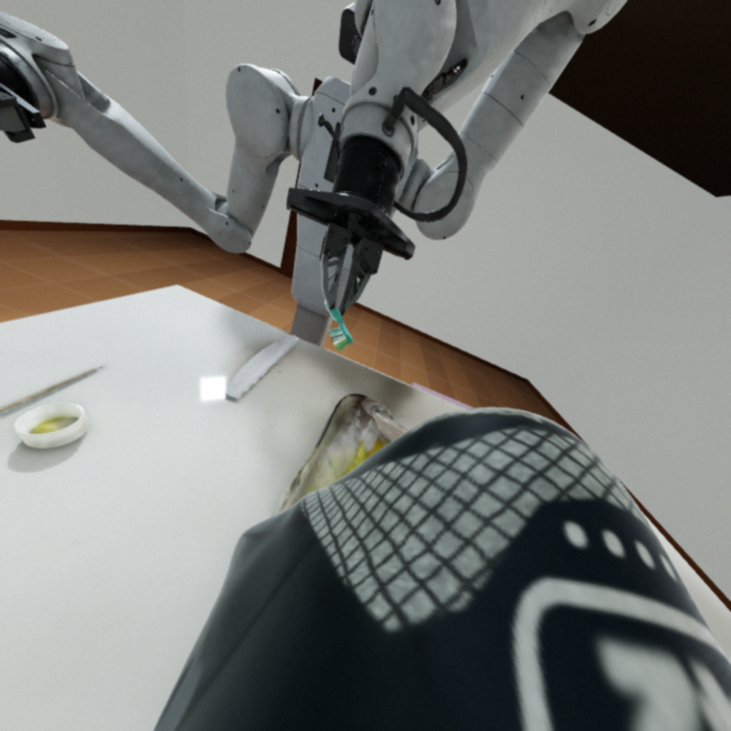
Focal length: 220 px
If I'm looking through this camera, how far away is the white bottle cap @ (63, 418)? (Unit: mm) Just the number.
182

depth of point (135, 417)
(Unit: mm) Just the number.
205

How far into the scene is the grey nail file @ (263, 363), counting from the camera? (Unit: mm) Just the number.
322

what's the real distance point (199, 365) to the grey nail file @ (263, 363)
(Unit: mm) Just the number.
75

